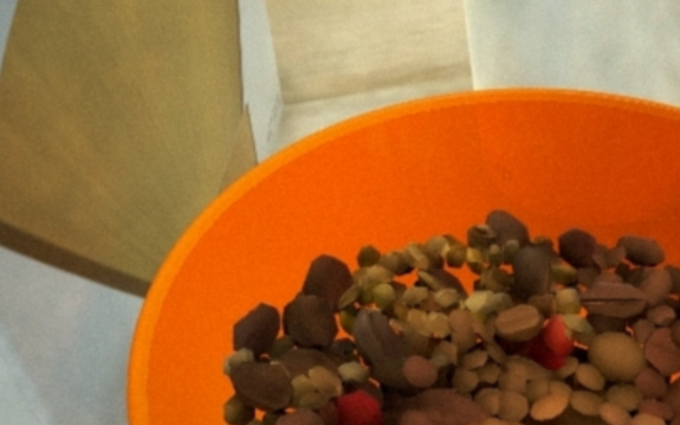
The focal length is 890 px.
Operator: depth from camera for the point at (x=202, y=73)
Answer in a sentence.
Robot: The point at (x=202, y=73) is at a depth of 7.4 inches.
Operator: What is the depth value of the point at (x=240, y=101)? Answer in a sentence.
Robot: The point at (x=240, y=101) sits 8.5 inches from the camera.
Operator: How far does the camera sit from the point at (x=244, y=351)? Answer in a sentence.
Robot: The z-distance from the camera to the point at (x=244, y=351) is 5.8 inches.
Operator: When you look at this picture and think about how far things are from the camera, which would you say is nearer, the point at (x=494, y=31) or the point at (x=398, y=404)? Answer in a sentence.
Robot: In the depth comparison of the point at (x=494, y=31) and the point at (x=398, y=404), the closer one is the point at (x=398, y=404).
Operator: Between the point at (x=504, y=404) and the point at (x=338, y=66), which is nearer the lens? Answer in a sentence.
Robot: Of the point at (x=338, y=66) and the point at (x=504, y=404), the one in front from the camera's view is the point at (x=504, y=404).
Operator: Tell me the distance between the point at (x=398, y=404) and the point at (x=202, y=73). Answer in a sentence.
Robot: The real-world distance between the point at (x=398, y=404) and the point at (x=202, y=73) is approximately 3.2 inches.
